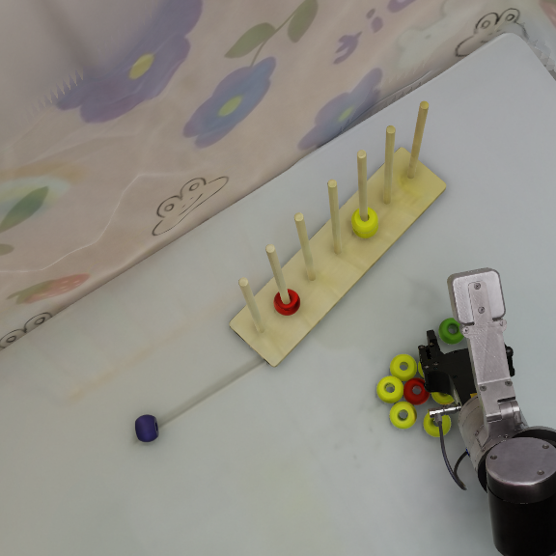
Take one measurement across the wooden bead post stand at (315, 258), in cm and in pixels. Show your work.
True size ≈ 27.1 cm
Edge pixels: (241, 337), (419, 150)
Apparent size = √((419 − 241)² + (337 − 150)²) = 258 px
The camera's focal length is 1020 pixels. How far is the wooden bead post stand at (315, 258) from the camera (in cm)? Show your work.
Distance from the camera = focal length × true size / apparent size = 1020 × 27.1 / 258 = 107.1 cm
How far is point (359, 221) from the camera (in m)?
1.066
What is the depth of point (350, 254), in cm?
109.9
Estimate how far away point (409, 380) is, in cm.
105.6
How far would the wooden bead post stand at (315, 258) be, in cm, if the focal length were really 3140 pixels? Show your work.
Distance from the camera = focal length × true size / apparent size = 3140 × 27.1 / 258 = 329.8 cm
